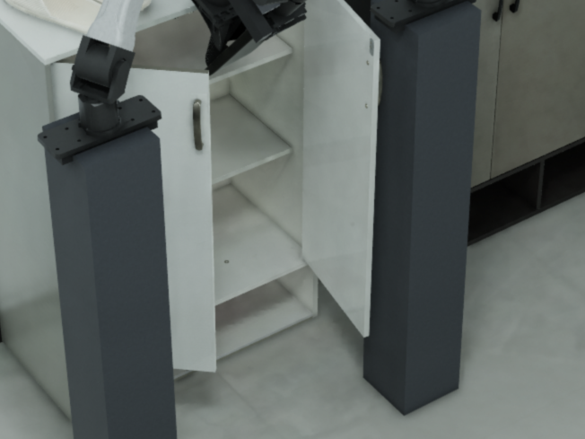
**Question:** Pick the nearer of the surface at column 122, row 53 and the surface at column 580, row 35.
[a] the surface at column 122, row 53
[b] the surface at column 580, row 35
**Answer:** a

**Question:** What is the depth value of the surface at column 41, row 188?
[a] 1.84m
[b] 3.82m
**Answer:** b

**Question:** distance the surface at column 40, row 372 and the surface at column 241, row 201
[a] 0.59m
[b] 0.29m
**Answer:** a

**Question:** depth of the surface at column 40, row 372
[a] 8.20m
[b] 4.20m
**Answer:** b

